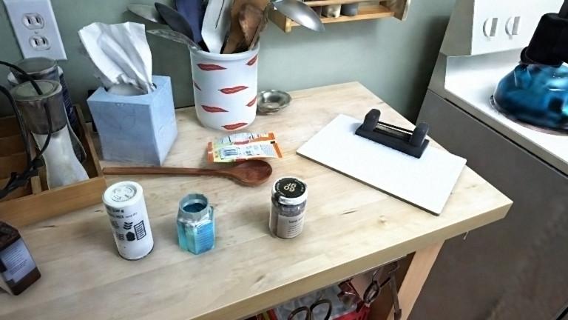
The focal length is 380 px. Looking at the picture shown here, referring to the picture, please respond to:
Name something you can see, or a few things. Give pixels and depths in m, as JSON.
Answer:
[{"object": "food packet", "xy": [242, 151], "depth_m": 0.715}, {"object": "blue tissue box", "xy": [123, 136], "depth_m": 0.684}, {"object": "small blue jar", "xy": [197, 229], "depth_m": 0.538}, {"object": "white utensil crock", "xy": [218, 92], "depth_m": 0.768}, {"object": "brown wooden spoon", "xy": [254, 173], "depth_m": 0.717}]

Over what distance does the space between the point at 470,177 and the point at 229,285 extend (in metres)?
0.52

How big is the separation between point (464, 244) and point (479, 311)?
0.20 m

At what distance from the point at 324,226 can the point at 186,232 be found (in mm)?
223

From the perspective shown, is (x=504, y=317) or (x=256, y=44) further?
(x=504, y=317)

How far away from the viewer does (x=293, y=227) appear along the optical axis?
0.58 m

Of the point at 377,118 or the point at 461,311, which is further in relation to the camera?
the point at 461,311

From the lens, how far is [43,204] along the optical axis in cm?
58.2

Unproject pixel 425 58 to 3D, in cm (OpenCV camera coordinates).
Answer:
(42.9, -30.8, 115.2)

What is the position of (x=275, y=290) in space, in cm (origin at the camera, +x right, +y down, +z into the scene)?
(-1.2, 18.2, 53.2)

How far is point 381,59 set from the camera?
1081 mm

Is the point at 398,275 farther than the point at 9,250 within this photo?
Yes

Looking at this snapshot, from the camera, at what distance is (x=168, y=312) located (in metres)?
0.49

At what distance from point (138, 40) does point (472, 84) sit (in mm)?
911

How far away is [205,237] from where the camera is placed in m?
0.56

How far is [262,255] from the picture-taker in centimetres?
57.2

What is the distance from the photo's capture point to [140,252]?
21.46 inches

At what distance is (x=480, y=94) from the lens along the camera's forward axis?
104.7cm
